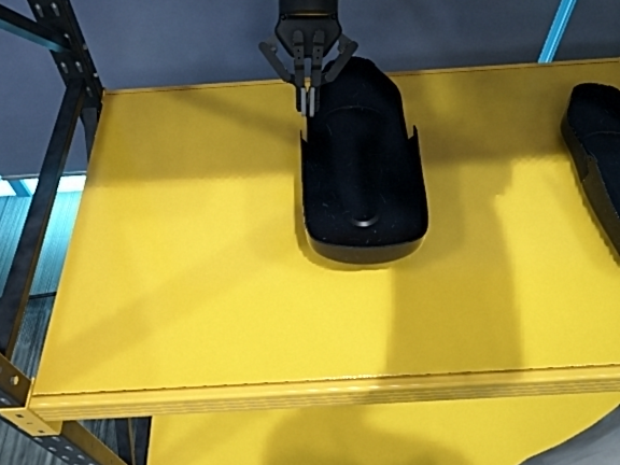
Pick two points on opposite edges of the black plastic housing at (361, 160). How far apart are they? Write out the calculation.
Actual span ≈ 14.6 cm
Endpoints: (301, 166), (419, 155)
Apparent span = √((419 - 301)² + (166 - 155)²) = 119 px
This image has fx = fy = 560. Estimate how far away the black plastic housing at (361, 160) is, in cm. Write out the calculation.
Depth = focal length · actual span / apparent span = 560 · 14.6 / 119 = 68.7 cm
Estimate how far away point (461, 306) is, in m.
0.644
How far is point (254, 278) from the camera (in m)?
0.681
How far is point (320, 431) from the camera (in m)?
1.073
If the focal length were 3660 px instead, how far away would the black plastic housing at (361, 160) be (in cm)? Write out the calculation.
Depth = focal length · actual span / apparent span = 3660 · 14.6 / 119 = 449.0 cm
